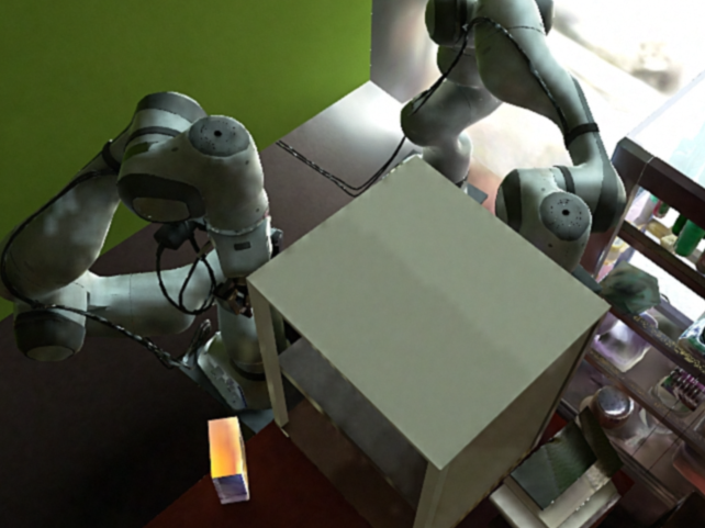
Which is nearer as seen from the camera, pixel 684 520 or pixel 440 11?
pixel 440 11

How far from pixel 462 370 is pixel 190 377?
955mm

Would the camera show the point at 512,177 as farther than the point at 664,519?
No

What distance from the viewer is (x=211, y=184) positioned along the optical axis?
3.078ft

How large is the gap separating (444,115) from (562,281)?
0.754 metres

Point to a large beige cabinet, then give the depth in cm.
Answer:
[384, 318], 87.8 cm

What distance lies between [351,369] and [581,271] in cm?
50.2

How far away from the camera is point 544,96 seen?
1174 mm

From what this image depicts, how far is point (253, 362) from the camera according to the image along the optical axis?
4.355ft

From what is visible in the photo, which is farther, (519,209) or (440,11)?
(440,11)

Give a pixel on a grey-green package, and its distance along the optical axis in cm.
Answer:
(634, 296), 168.6 cm

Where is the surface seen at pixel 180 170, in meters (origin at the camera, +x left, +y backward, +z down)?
(0.204, -0.932, -0.111)

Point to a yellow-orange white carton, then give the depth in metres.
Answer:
(226,439), 1.160 metres

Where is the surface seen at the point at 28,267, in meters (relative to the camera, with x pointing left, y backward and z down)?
(0.445, -1.078, 0.005)

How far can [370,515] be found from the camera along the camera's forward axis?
117.4 cm

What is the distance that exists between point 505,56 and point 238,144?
0.466m

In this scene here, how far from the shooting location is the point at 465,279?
2.977 ft

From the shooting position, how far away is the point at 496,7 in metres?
1.194

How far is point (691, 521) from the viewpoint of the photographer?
1630mm

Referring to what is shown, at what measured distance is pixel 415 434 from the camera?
2.632 ft
